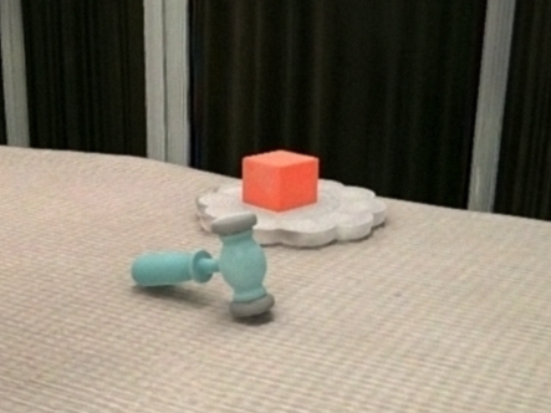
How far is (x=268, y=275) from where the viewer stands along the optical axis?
747 mm

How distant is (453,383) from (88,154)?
67.9 cm

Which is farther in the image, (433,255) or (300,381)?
(433,255)

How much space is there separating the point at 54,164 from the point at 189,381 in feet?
1.927

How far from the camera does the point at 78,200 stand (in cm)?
94.9

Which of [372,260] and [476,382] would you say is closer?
[476,382]

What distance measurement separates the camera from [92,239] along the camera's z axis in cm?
83.1

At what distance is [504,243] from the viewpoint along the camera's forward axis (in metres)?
0.830

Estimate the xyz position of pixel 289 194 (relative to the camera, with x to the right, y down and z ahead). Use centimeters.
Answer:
(1.3, -1.1, 86.3)

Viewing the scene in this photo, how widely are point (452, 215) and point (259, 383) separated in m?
0.400

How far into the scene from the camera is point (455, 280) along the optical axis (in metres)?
0.739

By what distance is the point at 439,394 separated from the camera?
0.554 m

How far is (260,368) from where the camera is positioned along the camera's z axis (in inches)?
23.07

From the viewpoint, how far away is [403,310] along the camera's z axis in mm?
680

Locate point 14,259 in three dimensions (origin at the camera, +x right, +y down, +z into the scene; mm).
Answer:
(-222, 45, 779)

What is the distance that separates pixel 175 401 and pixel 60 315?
6.29 inches

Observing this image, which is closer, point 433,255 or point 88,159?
point 433,255
